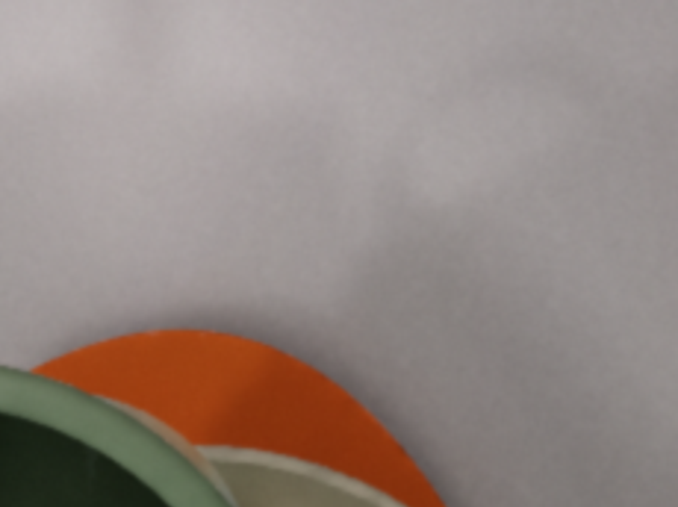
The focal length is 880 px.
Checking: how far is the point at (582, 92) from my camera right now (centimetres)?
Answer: I'd estimate 28.1 centimeters.
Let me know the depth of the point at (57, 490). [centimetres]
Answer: I'd estimate 16.6 centimeters.
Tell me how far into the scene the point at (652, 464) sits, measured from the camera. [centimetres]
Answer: I'd estimate 26.1 centimeters.
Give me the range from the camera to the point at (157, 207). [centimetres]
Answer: The point at (157, 207) sits about 27.6 centimeters away.
